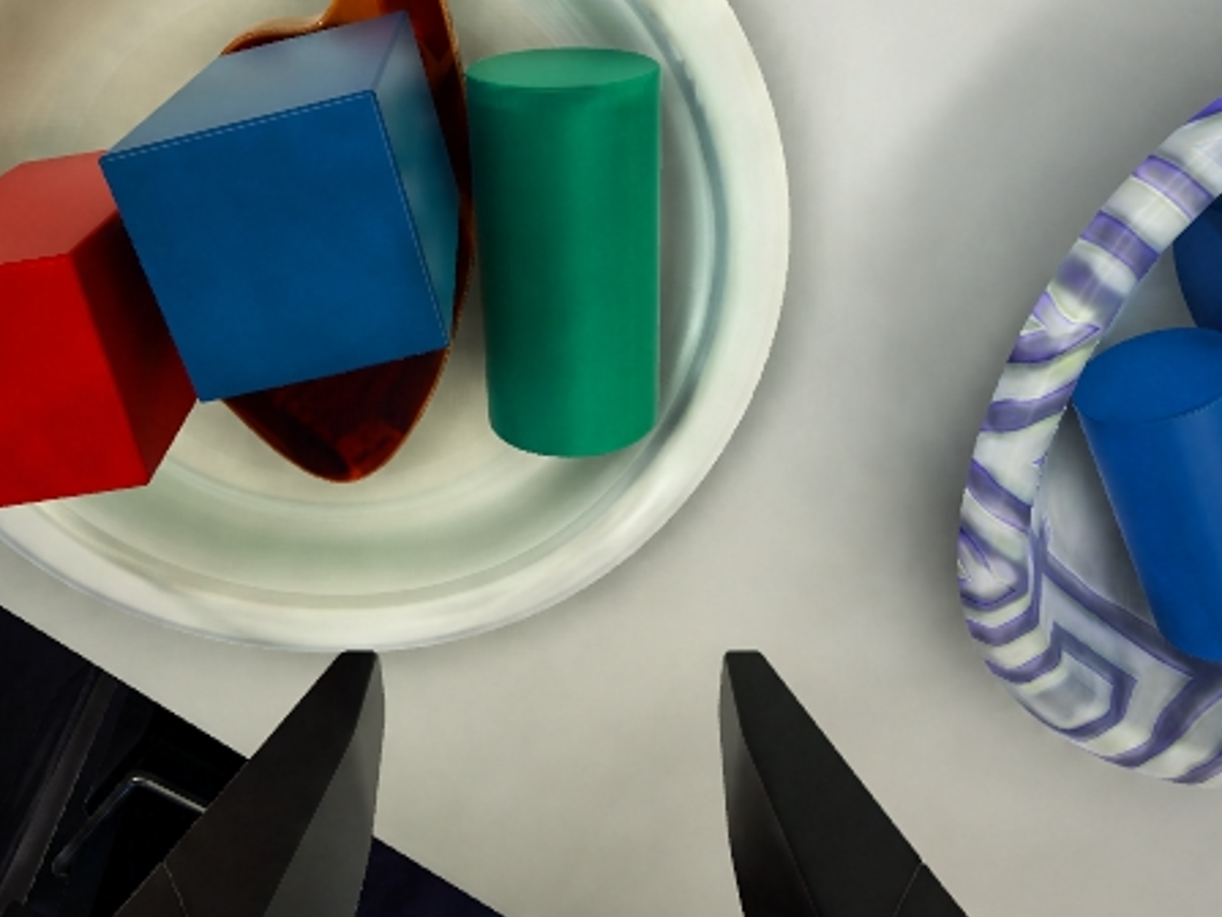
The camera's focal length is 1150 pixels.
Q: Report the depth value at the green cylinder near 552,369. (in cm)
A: 18.0 cm
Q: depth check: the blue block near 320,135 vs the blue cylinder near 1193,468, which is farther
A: the blue cylinder
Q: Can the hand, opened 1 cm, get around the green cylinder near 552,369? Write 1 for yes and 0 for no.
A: 0
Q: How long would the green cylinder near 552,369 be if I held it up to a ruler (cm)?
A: 6.4 cm
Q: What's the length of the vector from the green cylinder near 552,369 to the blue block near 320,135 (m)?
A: 0.069 m
